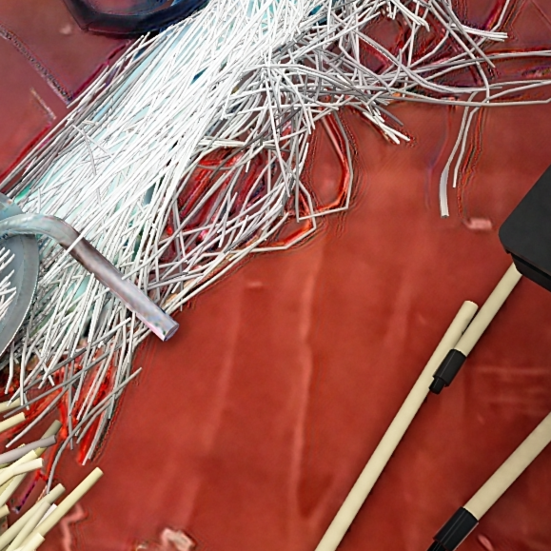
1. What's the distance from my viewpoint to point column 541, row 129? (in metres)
Roughly 0.442 m
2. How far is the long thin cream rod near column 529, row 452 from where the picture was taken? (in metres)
Roughly 0.307 m
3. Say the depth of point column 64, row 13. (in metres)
Roughly 0.580 m
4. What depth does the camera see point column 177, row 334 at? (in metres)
Roughly 0.397 m
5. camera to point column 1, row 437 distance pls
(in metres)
Roughly 0.375 m
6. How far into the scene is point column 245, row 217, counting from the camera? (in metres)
Roughly 0.436 m
